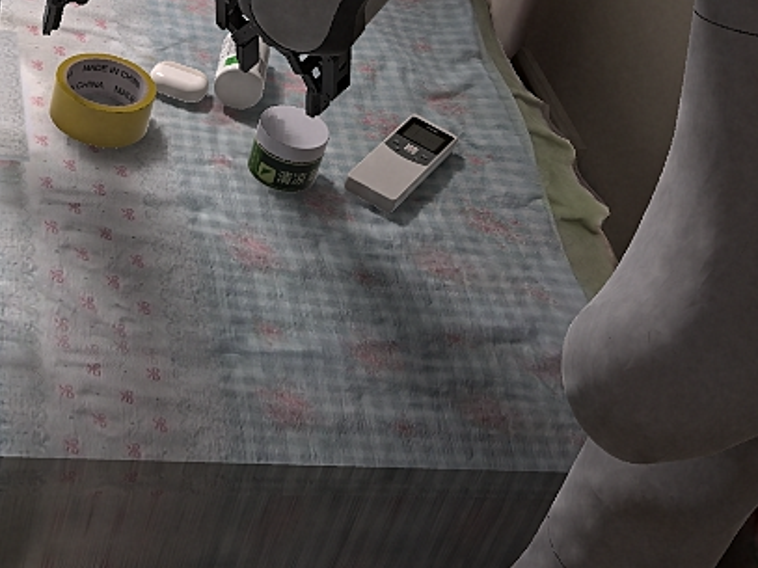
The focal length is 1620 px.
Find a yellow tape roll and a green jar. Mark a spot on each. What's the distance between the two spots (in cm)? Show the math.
Yellow tape roll: at (116, 129), depth ≈ 148.6 cm
Green jar: at (274, 168), depth ≈ 150.4 cm
Offset in the image plane ≈ 14.8 cm
Depth offset = 150.4 - 148.6 = 1.8 cm
Straight-line distance = √(offset in the image plane² + depth offset²) = √(14.8² + 1.8²) = 14.9 cm
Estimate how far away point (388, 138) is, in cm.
160.4
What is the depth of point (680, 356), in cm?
86.2
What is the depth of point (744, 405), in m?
0.88
